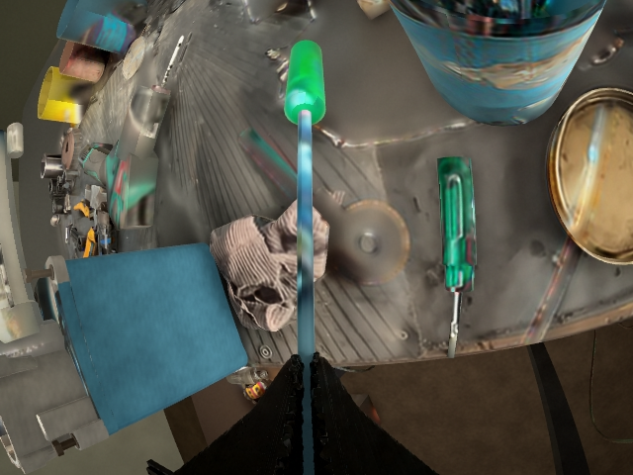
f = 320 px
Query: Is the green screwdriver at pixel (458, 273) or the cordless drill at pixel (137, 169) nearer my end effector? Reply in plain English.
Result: Closer one's the green screwdriver.
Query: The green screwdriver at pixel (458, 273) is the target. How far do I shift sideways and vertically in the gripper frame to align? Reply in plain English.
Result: You'd move 9.7 cm right and 2.0 cm down.
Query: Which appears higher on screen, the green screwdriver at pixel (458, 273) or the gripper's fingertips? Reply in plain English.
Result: The green screwdriver at pixel (458, 273) is higher in the 2D image.
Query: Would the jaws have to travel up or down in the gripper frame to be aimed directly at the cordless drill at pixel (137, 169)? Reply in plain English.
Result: You'd move up.
